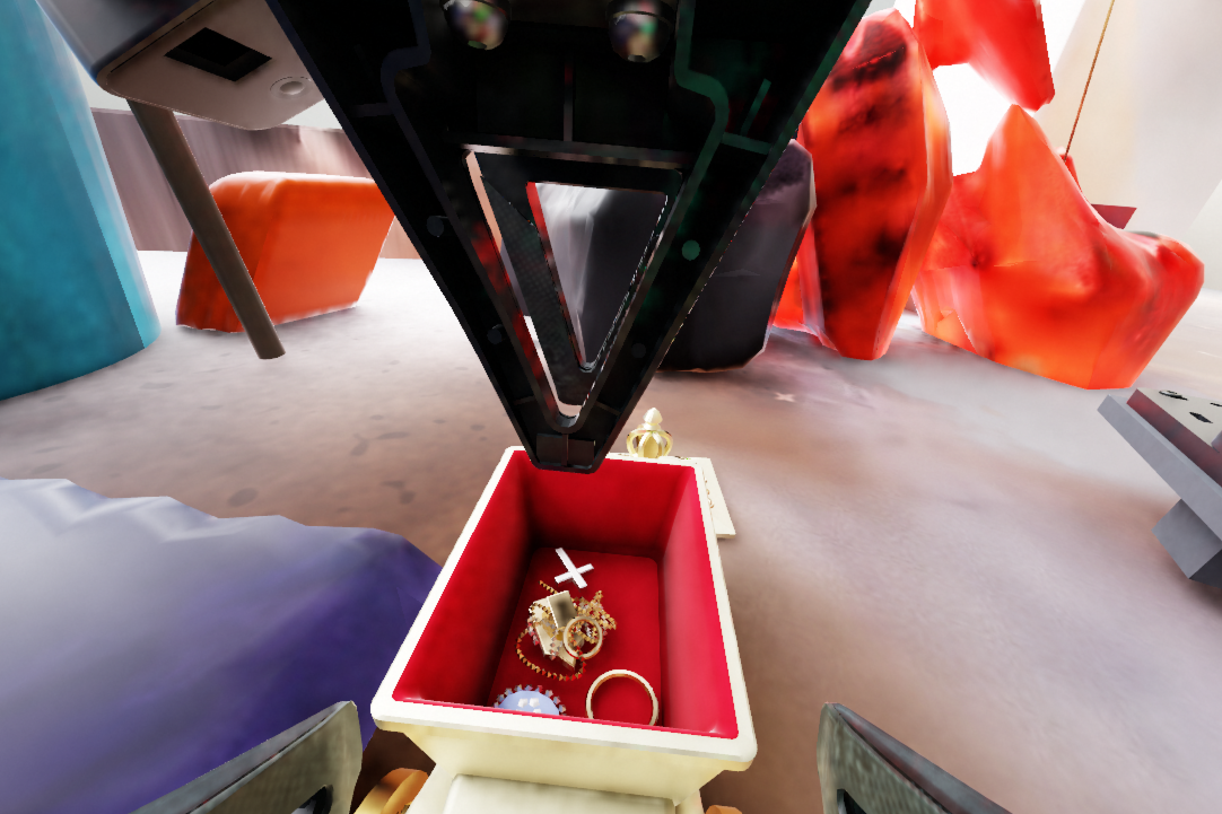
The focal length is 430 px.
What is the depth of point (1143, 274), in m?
0.42
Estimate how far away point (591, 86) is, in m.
0.06
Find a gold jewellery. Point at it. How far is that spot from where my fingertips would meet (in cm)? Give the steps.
Where the fingertips would meet: pixel (584, 737), depth ~ 7.7 cm
Gold jewellery: pixel (566, 623), depth ~ 12.1 cm
Forward = object depth - fingertip depth = 12.1 - 7.7 = 4.4 cm
Right of the fingertips ~ -0.8 cm
Down from the fingertips ~ -0.2 cm
Total distance = sqrt(forward**2 + right**2 + down**2) = sqrt(4.4**2 + (-0.8)**2 + (-0.2)**2) = 4.5 cm
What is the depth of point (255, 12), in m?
0.07
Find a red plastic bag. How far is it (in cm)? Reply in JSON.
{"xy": [1020, 212], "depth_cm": 44.3}
